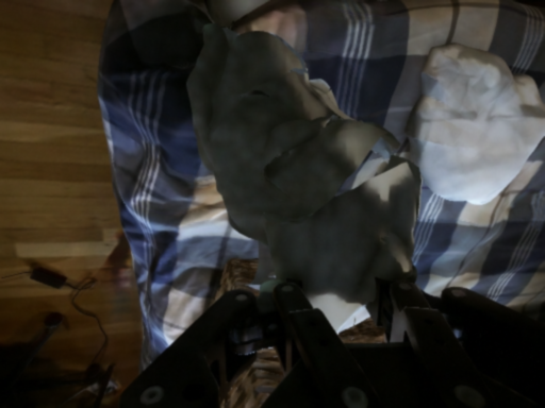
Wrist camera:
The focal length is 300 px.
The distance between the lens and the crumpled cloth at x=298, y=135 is 0.16 meters.
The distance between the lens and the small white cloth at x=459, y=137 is 0.43 meters.
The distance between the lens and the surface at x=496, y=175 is 0.45 meters.
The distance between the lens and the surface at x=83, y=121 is 0.96 meters.
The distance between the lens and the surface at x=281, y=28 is 0.37 meters.
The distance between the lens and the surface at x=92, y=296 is 1.26 meters.
